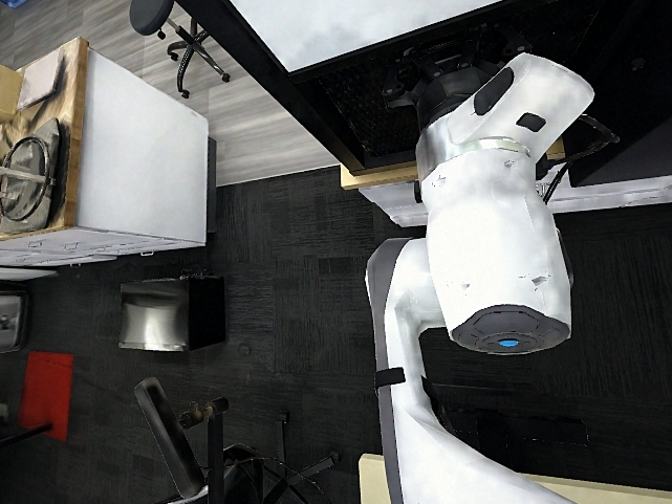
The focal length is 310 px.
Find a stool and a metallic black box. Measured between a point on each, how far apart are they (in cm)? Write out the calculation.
Stool: pixel (149, 21), depth ≈ 174.2 cm
Metallic black box: pixel (176, 325), depth ≈ 164.1 cm
Gap in the image plane ≈ 166.8 cm
Depth gap = 174.2 - 164.1 = 10.1 cm
Straight-line distance = √(gap in the image plane² + depth gap²) = √(166.8² + 10.1²) = 167.1 cm
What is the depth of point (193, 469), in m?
0.492
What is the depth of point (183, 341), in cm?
160.7
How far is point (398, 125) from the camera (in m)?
0.553
